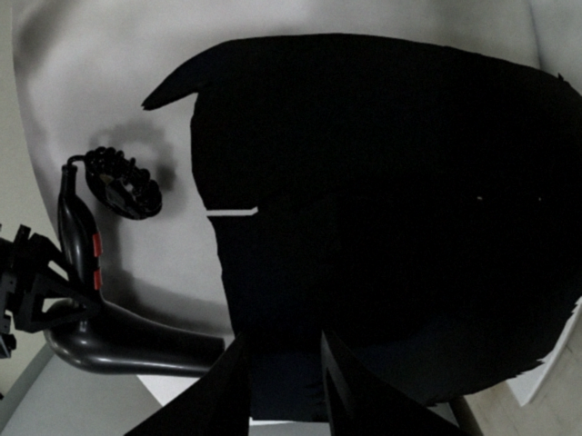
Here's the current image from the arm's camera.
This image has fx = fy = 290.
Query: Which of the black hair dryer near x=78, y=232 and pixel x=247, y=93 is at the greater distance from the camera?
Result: the black hair dryer near x=78, y=232
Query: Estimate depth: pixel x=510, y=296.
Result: 10.4 cm
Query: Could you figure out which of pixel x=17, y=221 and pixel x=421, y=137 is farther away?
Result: pixel x=17, y=221
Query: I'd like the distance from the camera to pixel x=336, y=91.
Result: 9.5 cm
